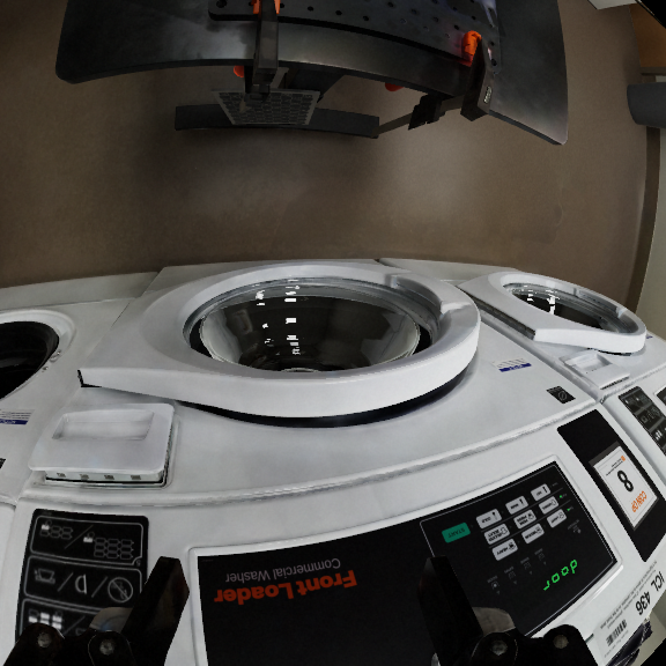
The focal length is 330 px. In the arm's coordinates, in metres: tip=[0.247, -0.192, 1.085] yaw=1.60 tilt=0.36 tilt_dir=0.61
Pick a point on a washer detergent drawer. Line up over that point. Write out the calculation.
Washer detergent drawer: at (101, 449)
Where the gripper would land: (237, 229)
Offset right in the image ≈ -0.146 m
Offset up in the image ≈ -0.067 m
Image right, in the arm's axes = (cos(yaw), sin(yaw)) = (cos(1.60), sin(1.60)) = (-0.029, 1.000)
Image up, in the arm's axes = (-sin(yaw), cos(yaw)) = (-1.000, -0.029)
Move = offset right · image right + offset up · image up = -0.146 · (-0.029, 1.000) + (-0.067) · (-1.000, -0.029) = (0.071, -0.144) m
New position = tip + move = (0.247, -0.192) + (0.071, -0.144) = (0.318, -0.336) m
Distance to move = √(0.071² + (-0.144)²) = 0.161 m
Lined up before moving (within 0.02 m)? 0.161 ≥ 0.02, so no
